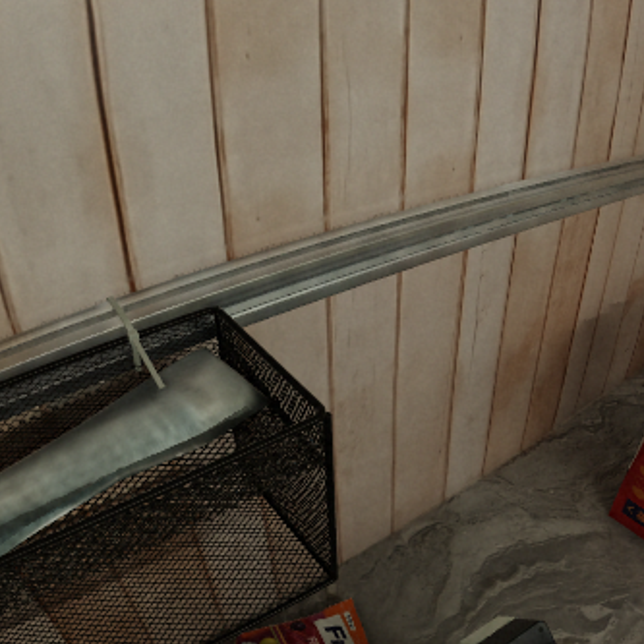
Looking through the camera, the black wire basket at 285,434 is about 240 mm away.
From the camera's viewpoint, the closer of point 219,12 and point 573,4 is point 219,12.
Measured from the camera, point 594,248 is 639 mm away.
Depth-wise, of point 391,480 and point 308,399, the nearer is point 308,399.
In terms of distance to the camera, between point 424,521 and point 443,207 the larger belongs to point 424,521.
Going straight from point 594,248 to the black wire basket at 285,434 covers 527 mm.
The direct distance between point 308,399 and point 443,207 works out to 225 mm.
